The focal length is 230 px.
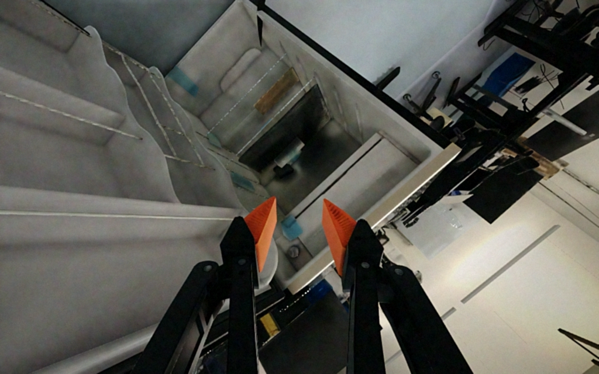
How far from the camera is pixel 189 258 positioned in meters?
0.365

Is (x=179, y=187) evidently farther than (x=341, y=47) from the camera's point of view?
No

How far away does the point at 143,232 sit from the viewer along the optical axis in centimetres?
31.6

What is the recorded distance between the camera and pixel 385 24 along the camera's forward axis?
130.5 centimetres

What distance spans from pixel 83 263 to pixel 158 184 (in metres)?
0.127

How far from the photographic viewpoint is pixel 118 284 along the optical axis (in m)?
0.262

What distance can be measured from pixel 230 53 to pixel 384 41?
106.5 cm

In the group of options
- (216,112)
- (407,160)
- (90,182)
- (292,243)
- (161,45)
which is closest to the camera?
(90,182)

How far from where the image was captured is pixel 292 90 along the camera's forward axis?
0.914 m

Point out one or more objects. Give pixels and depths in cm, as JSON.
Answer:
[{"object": "brown strip", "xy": [264, 100], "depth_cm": 81.0}]

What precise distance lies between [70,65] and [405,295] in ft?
2.527

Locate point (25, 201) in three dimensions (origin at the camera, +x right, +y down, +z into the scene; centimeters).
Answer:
(-23.8, 1.3, 19.8)

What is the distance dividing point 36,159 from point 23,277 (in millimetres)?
177

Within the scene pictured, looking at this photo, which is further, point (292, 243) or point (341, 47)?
point (341, 47)

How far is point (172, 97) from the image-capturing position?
802 mm

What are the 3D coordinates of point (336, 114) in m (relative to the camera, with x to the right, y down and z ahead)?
(0.134, -0.260, 0.818)

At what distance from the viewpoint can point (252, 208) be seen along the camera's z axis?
64.2cm

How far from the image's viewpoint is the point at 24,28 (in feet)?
1.571
